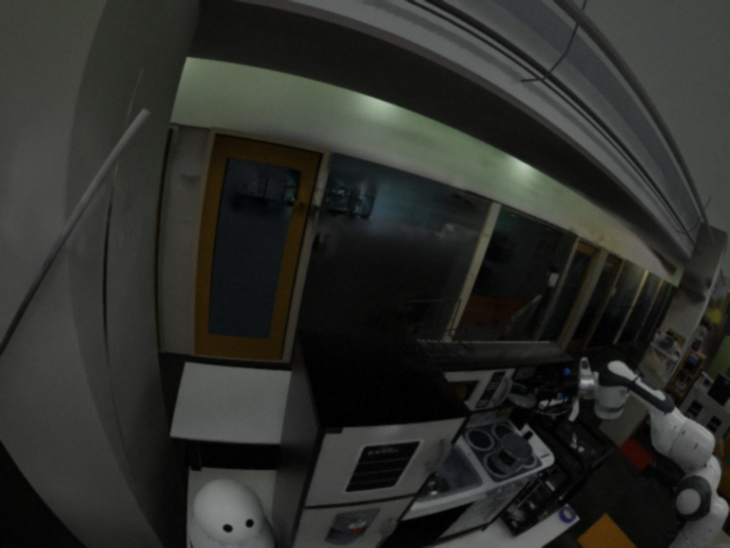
direct distance pixel (x=408, y=364)–the grey pot at pixel (x=515, y=450) - 64 cm
pixel (x=428, y=446) distance from pixel (x=253, y=476) - 97 cm
line length pixel (x=460, y=431) to pixel (x=318, y=479) - 29 cm
